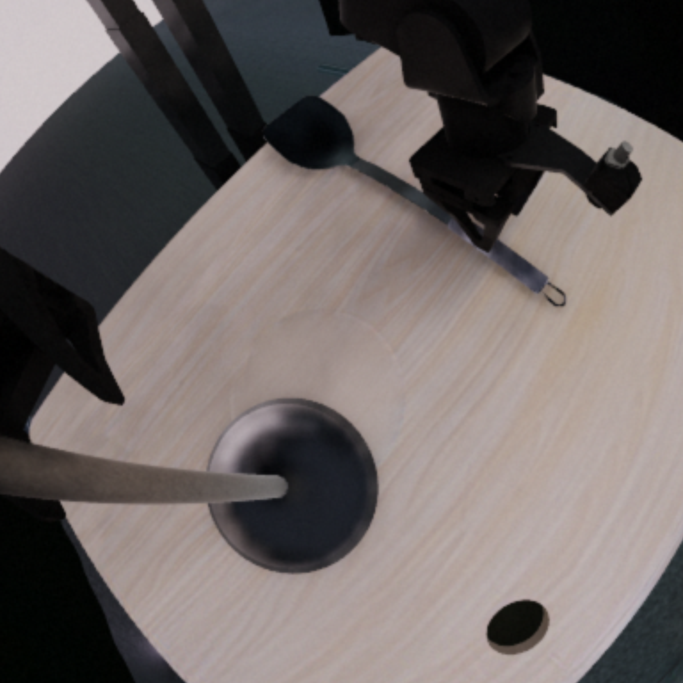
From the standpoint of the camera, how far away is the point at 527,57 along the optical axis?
0.543 ft

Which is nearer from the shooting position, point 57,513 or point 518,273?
point 57,513

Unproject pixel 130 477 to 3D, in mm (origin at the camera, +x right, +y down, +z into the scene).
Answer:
(-76, 52, 123)

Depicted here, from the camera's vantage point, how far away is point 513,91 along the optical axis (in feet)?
0.52

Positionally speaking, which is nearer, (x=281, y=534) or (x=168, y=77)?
(x=281, y=534)

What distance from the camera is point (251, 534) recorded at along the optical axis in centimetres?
27.3

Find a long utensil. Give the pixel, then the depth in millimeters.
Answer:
[313,148], 401 millimeters

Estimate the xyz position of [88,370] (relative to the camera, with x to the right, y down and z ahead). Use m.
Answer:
(-0.098, 0.014, 0.128)

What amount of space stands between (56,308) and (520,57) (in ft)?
0.95

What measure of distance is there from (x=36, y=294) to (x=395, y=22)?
0.22 meters

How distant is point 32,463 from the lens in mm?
82

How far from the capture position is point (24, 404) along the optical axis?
0.535 ft

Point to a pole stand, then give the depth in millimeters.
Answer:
(310,513), 267 millimeters

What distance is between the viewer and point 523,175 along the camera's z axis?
0.700 ft

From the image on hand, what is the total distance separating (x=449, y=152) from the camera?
0.727 ft

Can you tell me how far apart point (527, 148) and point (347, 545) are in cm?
29.8

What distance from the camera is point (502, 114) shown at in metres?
0.18

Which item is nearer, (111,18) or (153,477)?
(153,477)

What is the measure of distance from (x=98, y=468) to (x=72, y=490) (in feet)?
0.05
